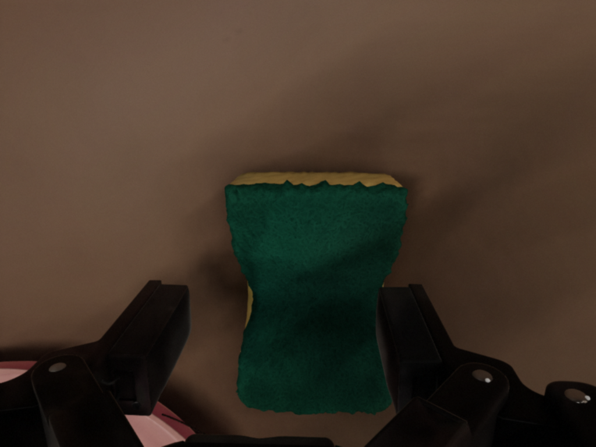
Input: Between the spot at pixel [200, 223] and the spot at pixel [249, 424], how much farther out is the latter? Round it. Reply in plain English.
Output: The depth gap between the spot at pixel [200, 223] and the farther spot at pixel [249, 424] is 3 cm.
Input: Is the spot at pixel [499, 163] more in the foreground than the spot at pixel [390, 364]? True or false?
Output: False.
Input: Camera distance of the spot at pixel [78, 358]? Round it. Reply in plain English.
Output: The z-distance from the camera to the spot at pixel [78, 358] is 11 cm.
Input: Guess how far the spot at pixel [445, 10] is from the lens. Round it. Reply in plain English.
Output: The distance from the camera to the spot at pixel [445, 10] is 17 cm.
